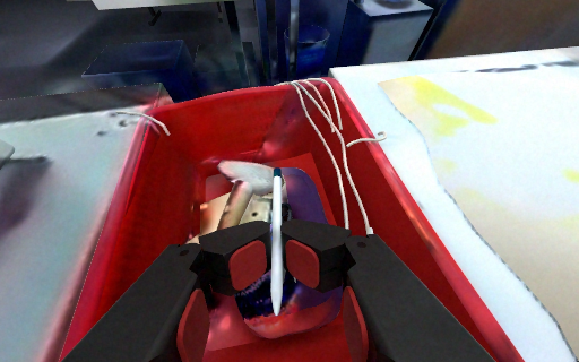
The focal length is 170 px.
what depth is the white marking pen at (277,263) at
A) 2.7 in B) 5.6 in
B)

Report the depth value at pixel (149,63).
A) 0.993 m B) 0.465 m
A)

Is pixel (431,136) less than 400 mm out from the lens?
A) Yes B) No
A)

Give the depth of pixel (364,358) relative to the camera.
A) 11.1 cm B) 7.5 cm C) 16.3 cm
B)

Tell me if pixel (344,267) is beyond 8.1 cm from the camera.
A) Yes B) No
A)

